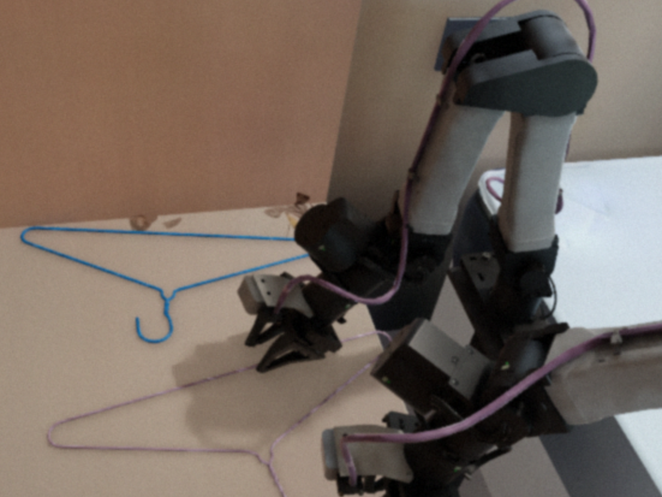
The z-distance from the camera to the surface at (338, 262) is 86.8 cm.
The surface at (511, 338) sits 64.4 cm from the camera.
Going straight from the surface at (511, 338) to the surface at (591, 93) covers 25.1 cm.
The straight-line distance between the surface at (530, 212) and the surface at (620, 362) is 32.9 cm.
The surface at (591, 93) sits 71.9 cm from the camera.
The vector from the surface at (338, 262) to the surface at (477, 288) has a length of 24.6 cm.
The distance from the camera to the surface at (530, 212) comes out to 85.0 cm.
